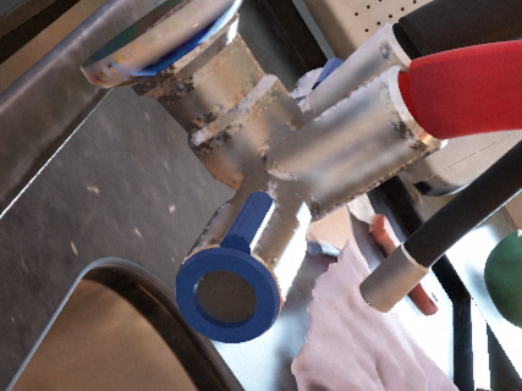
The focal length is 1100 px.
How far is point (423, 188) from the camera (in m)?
1.21
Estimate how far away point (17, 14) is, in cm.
184.6
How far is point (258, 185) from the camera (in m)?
0.28
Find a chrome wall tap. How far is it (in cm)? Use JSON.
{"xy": [367, 124], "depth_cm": 26.3}
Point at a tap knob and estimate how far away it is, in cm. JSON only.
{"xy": [229, 290], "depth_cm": 24.8}
